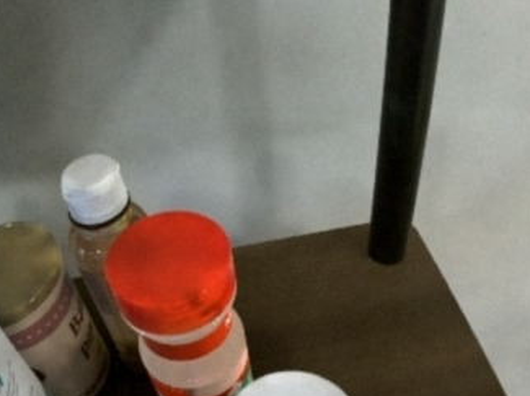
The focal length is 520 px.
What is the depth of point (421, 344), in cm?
32.5
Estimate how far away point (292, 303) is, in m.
0.349
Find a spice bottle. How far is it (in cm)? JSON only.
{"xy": [212, 378], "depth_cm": 22.9}
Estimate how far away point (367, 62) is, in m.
0.417
